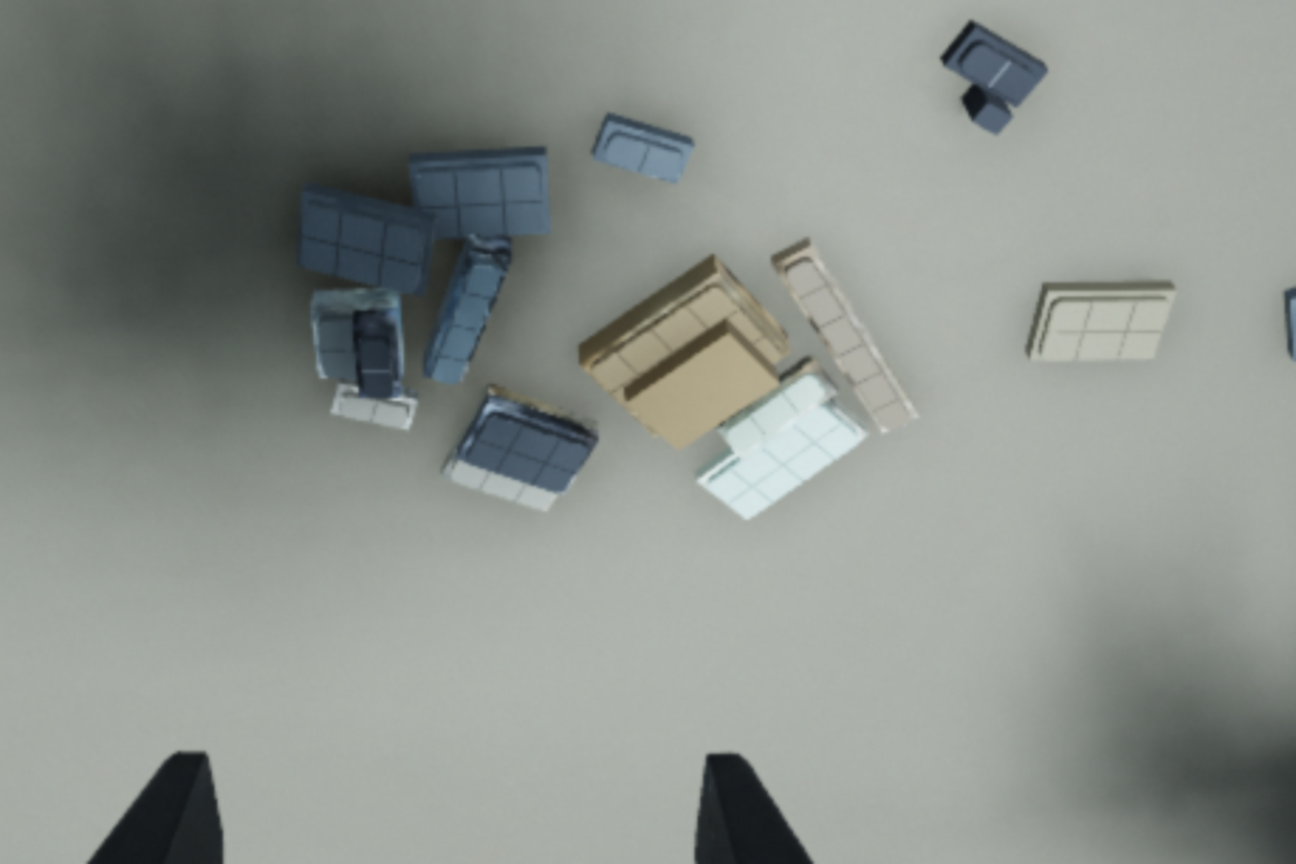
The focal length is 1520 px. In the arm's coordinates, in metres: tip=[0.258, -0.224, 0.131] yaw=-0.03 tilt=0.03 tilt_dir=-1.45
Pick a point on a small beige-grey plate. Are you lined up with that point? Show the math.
Small beige-grey plate: pixel (1105, 320)
Where the gripper would land: (473, 38)
Gap right in the picture ≈ 0.117 m
Gap up in the picture ≈ -0.054 m
Picture right, in the arm's axes = (cos(yaw), sin(yaw)) = (cos(-0.03), sin(-0.03)) = (1.000, -0.030)
Picture up, in the arm's axes = (-sin(yaw), cos(yaw)) = (0.030, 1.000)
Move = gap right * picture right + gap up * picture up = 0.117 * (1.000, -0.030) + (-0.054) * (0.030, 1.000) = (0.115, -0.058) m
New position = tip + move = (0.258, -0.224) + (0.115, -0.058) = (0.373, -0.282) m
Length of the move = sqrt(0.115^2 + (-0.058)^2) = 0.129 m
Lined up (within 0.02 m)? 0.129 >= 0.02, so no
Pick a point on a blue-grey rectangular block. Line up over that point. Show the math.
Blue-grey rectangular block: pixel (472, 201)
Where the gripper would land: (473, 38)
Gap right in the picture ≈ 0.000 m
Gap up in the picture ≈ -0.027 m
Picture right, in the arm's axes = (cos(yaw), sin(yaw)) = (cos(-0.03), sin(-0.03)) = (1.000, -0.030)
Picture up, in the arm's axes = (-sin(yaw), cos(yaw)) = (0.030, 1.000)
Move = gap right * picture right + gap up * picture up = 0.000 * (1.000, -0.030) + (-0.027) * (0.030, 1.000) = (-0.001, -0.027) m
New position = tip + move = (0.258, -0.224) + (-0.001, -0.027) = (0.257, -0.251) m
Length of the move = sqrt((-0.001)^2 + (-0.027)^2) = 0.027 m
Lined up before moving (within 0.02 m)? 0.027 >= 0.02, so no
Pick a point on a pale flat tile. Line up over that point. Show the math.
Pale flat tile: pixel (820, 424)
Where the gripper would land: (473, 38)
Gap right in the picture ≈ 0.067 m
Gap up in the picture ≈ -0.078 m
Picture right, in the arm's axes = (cos(yaw), sin(yaw)) = (cos(-0.03), sin(-0.03)) = (1.000, -0.030)
Picture up, in the arm's axes = (-sin(yaw), cos(yaw)) = (0.030, 1.000)
Move = gap right * picture right + gap up * picture up = 0.067 * (1.000, -0.030) + (-0.078) * (0.030, 1.000) = (0.065, -0.080) m
New position = tip + move = (0.258, -0.224) + (0.065, -0.080) = (0.323, -0.304) m
Length of the move = sqrt(0.065^2 + (-0.080)^2) = 0.103 m
Lined up before moving (within 0.02 m)? 0.103 >= 0.02, so no
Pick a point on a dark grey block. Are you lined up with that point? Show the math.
Dark grey block: pixel (554, 444)
Where the gripper would land: (473, 38)
Gap right in the picture ≈ 0.015 m
Gap up in the picture ≈ -0.081 m
Picture right, in the arm's axes = (cos(yaw), sin(yaw)) = (cos(-0.03), sin(-0.03)) = (1.000, -0.030)
Picture up, in the arm's axes = (-sin(yaw), cos(yaw)) = (0.030, 1.000)
Move = gap right * picture right + gap up * picture up = 0.015 * (1.000, -0.030) + (-0.081) * (0.030, 1.000) = (0.013, -0.081) m
New position = tip + move = (0.258, -0.224) + (0.013, -0.081) = (0.271, -0.305) m
Length of the move = sqrt(0.013^2 + (-0.081)^2) = 0.082 m
Lined up (within 0.02 m)? 0.082 >= 0.02, so no
